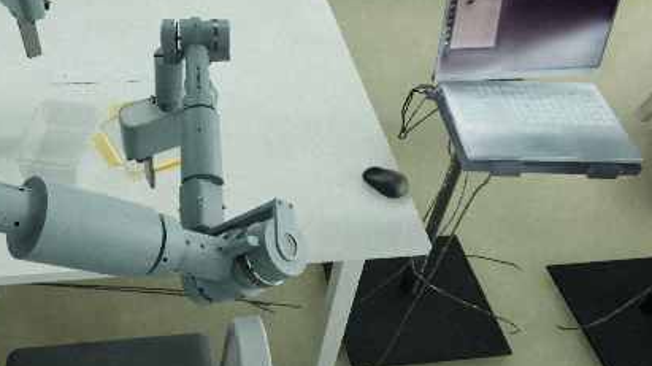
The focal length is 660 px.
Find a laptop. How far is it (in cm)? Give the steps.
Position in the image: (517, 29)
Edges: (436, 65), (602, 60)
Size in the image = √((602 - 436)² + (65 - 60)²) = 166 px
Real size ≈ 35.3 cm
Depth = focal length · real size / size in the image = 660 · 35.3 / 166 = 140.3 cm
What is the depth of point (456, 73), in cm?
134.4
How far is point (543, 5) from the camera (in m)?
1.286
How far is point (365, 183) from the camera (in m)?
1.365
